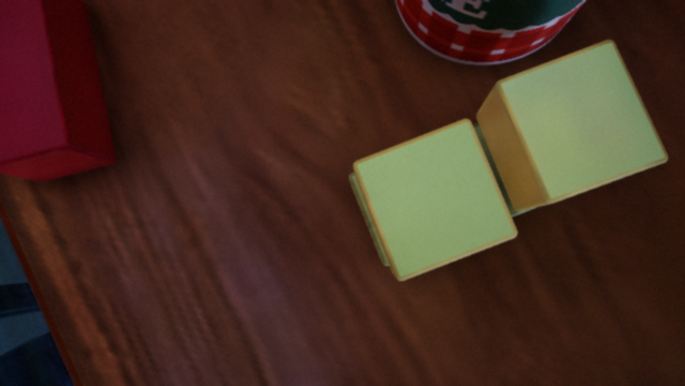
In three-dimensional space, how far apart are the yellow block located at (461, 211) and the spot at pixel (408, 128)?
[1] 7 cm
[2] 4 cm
1
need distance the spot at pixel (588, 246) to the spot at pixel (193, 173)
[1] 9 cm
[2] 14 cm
2
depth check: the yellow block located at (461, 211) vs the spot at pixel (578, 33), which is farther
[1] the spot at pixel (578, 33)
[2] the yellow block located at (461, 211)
1
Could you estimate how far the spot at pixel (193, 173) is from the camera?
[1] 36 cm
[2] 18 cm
2
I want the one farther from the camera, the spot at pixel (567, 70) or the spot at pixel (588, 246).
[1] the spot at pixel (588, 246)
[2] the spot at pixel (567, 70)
1
